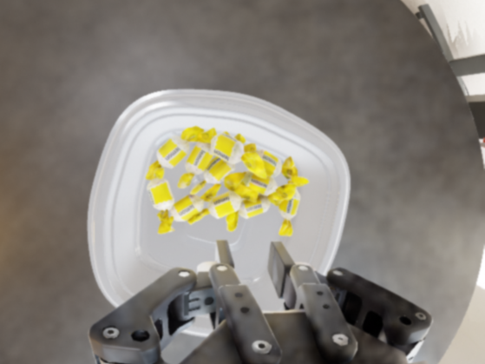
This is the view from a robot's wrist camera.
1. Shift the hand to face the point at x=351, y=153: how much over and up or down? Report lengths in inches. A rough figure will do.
Right: 4 inches, up: 3 inches
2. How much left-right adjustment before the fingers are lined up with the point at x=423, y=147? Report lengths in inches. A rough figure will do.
Right: 8 inches
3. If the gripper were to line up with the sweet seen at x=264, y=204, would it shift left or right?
Right
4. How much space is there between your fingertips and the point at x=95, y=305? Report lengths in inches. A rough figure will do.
Approximately 7 inches
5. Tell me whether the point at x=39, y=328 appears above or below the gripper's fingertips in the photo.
Below
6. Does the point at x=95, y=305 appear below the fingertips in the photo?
Yes
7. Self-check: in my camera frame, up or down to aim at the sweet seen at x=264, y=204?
Up
